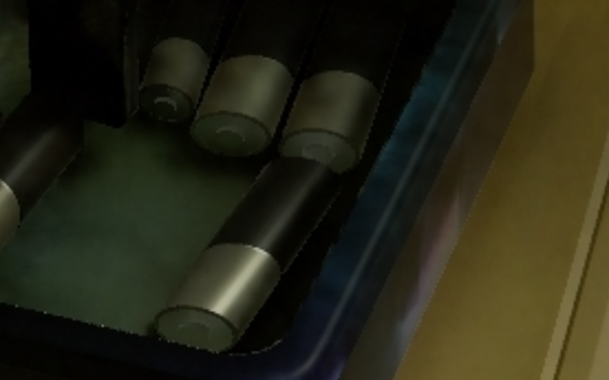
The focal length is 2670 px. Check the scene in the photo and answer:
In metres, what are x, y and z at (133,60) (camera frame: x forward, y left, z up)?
(0.512, 0.033, 0.025)

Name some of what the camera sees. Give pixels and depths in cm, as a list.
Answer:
- small battery [186, 69]: 53.3 cm
- large battery [268, 25]: 53.9 cm

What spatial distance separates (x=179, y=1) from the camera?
55.1 cm

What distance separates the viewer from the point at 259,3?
0.547 m

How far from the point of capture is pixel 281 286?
0.495 m

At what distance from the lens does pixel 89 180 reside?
1.697 feet

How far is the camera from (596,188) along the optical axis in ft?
1.741

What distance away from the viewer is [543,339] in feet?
1.620

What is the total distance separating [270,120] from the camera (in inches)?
20.46

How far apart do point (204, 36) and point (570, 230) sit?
8.5cm

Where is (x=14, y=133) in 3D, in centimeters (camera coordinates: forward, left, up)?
(50.6, 5.5, 1.1)

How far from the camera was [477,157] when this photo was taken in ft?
1.677

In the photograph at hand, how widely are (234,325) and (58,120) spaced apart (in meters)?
0.065
